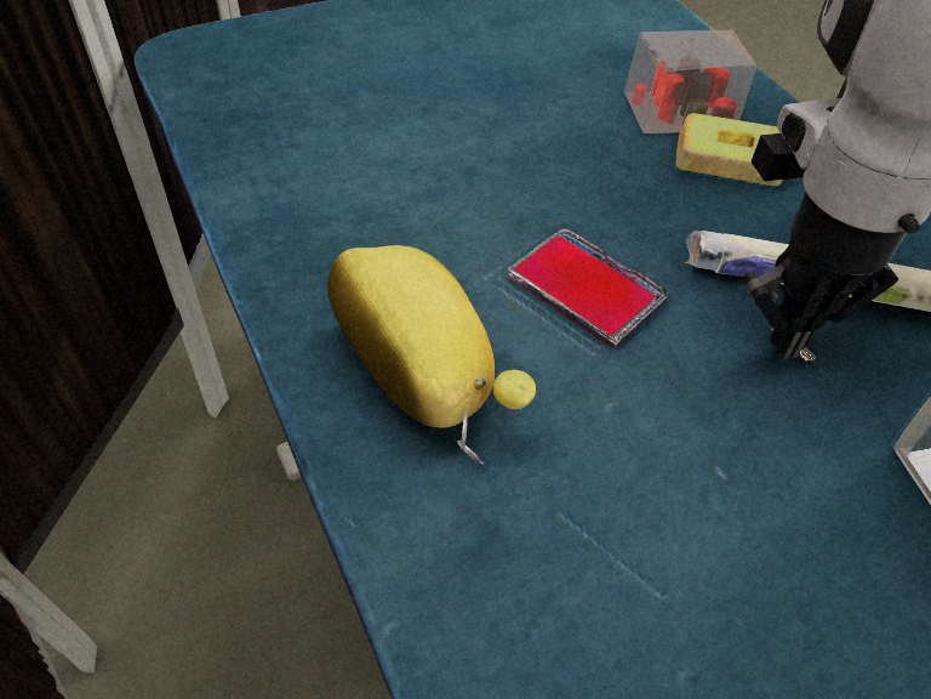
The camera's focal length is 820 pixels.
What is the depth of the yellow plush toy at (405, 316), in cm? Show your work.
Physical size ~ 16.0 cm
Endpoints: (353, 248), (477, 410)
Size in the image = sqrt((477 - 353)**2 + (410 - 248)**2) = 204 px
Depth = focal length * physical size / size in the image = 820 * 16.0 / 204 = 64.3 cm
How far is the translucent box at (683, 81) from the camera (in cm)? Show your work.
Physical size ~ 13.9 cm
Endpoints: (626, 83), (752, 79)
Size in the image = sqrt((752 - 626)**2 + (83 - 79)**2) = 126 px
Depth = focal length * physical size / size in the image = 820 * 13.9 / 126 = 90.5 cm
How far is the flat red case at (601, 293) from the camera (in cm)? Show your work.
Physical size ~ 12.8 cm
Endpoints: (534, 248), (643, 321)
Size in the image = sqrt((643 - 534)**2 + (321 - 248)**2) = 131 px
Depth = focal length * physical size / size in the image = 820 * 12.8 / 131 = 80.1 cm
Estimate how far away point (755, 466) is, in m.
0.653
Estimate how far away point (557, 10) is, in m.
1.090
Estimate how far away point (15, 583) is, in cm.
103.3
